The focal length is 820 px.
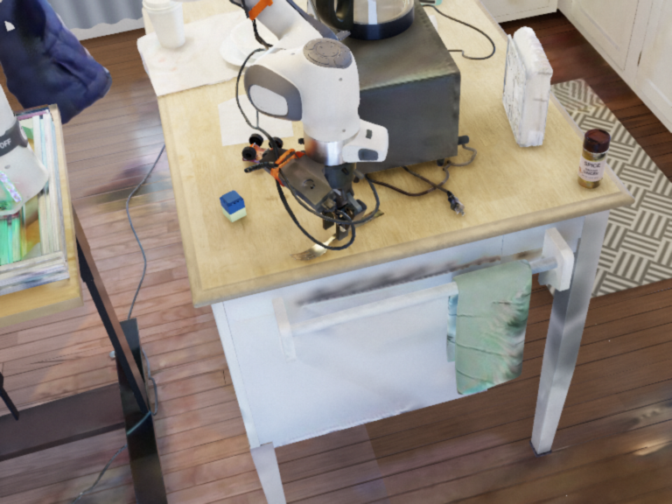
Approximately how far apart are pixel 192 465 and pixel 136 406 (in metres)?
0.219

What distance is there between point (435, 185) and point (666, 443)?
43.59 inches

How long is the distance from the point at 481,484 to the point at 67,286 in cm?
116.9

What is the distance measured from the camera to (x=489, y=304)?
1.473 metres

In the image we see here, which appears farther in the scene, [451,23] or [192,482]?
[192,482]

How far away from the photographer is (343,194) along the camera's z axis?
4.290 ft

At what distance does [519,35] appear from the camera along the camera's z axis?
152.7 cm

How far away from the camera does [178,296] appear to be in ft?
8.494

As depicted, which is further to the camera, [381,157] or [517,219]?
[517,219]

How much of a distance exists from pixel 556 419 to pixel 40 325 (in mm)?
1569

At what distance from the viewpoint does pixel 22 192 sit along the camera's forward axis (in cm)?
154.2

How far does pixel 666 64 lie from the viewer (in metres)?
2.807

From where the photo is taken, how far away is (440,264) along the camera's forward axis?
1488mm

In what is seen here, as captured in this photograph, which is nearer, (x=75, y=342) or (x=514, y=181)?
(x=514, y=181)

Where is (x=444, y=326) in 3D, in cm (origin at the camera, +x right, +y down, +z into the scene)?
(21.6, 14.8, 161.9)

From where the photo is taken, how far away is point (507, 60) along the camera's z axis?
62.97 inches

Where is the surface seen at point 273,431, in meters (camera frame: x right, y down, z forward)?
(-0.131, 0.377, 1.712)
